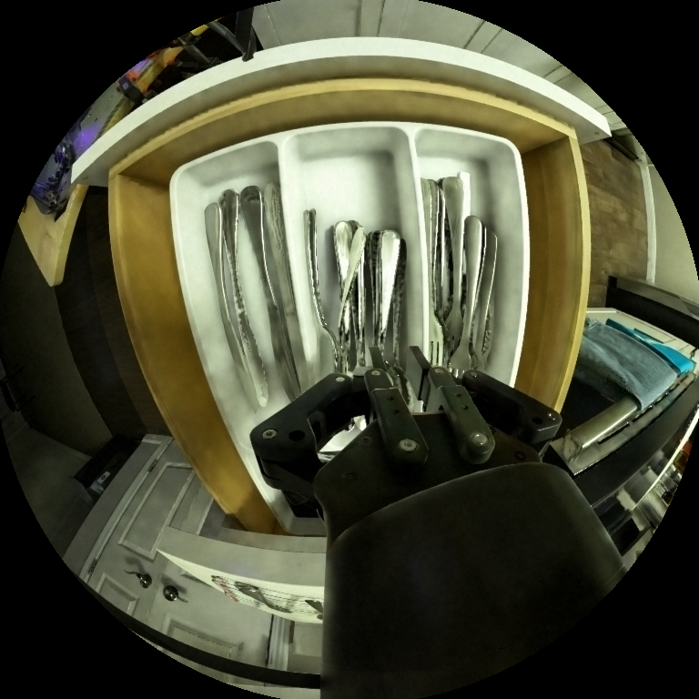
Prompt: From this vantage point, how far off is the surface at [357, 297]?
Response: Around 19.7 cm

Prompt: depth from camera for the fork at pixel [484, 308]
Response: Around 19.9 cm

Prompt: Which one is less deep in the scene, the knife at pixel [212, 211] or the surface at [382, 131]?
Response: The surface at [382, 131]

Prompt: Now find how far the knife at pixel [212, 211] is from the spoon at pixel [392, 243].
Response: Around 16.1 cm

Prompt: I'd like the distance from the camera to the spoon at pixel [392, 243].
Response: Around 18.0 cm

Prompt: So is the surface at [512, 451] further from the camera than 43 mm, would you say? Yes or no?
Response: Yes

